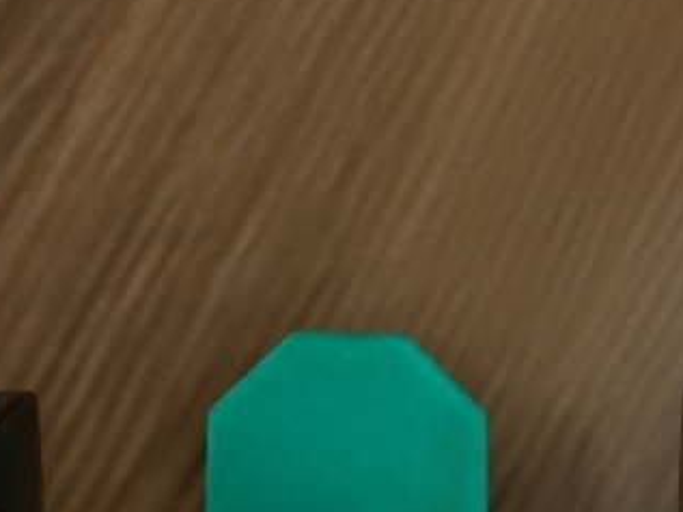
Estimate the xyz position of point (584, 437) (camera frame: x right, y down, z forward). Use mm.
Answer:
(40, 30, 209)

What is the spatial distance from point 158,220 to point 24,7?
47mm

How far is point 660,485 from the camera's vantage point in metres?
0.207

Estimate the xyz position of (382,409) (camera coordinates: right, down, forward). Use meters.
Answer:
(0.006, 0.021, 0.171)

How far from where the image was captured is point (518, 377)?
0.212m

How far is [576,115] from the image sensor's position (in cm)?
22.2

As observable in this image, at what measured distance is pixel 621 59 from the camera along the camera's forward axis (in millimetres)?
223

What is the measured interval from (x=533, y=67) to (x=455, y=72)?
0.014 m

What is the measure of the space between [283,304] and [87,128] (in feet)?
0.154

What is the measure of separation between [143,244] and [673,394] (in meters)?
0.093

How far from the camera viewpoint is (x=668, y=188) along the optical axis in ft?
0.715

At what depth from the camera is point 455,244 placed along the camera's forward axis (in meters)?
0.217

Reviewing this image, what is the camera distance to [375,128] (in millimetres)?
222

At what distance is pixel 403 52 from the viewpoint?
22.5cm
